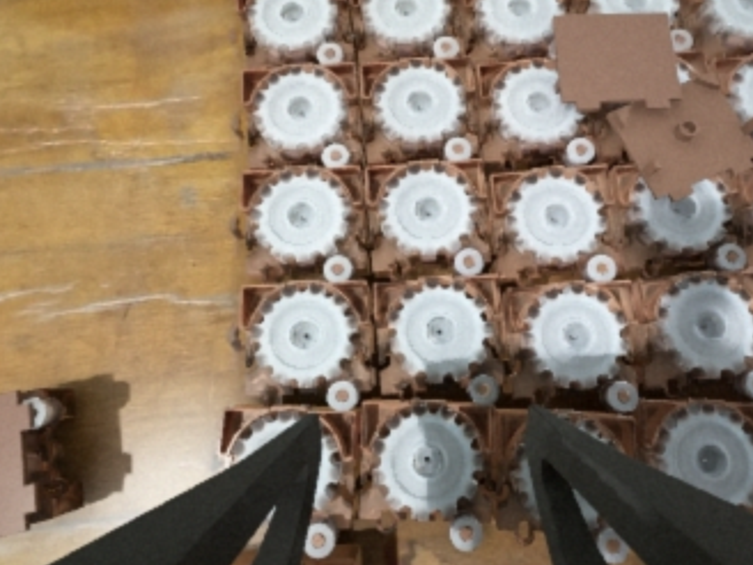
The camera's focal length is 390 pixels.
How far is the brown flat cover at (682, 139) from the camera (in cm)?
19.8
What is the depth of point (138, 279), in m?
0.207
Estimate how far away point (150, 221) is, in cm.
21.3
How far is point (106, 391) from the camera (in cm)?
19.7
